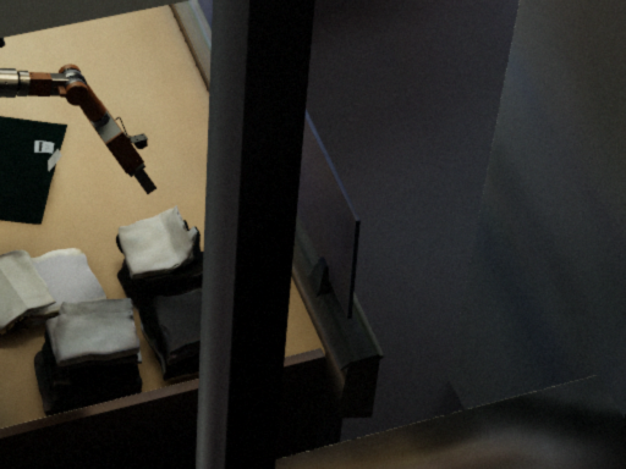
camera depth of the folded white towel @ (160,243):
4.46 m
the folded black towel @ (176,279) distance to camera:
4.42 m
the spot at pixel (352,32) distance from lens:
6.12 m
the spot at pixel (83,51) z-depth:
4.94 m
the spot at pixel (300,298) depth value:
4.49 m
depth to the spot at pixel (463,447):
4.26 m
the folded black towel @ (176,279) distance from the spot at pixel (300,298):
0.27 m
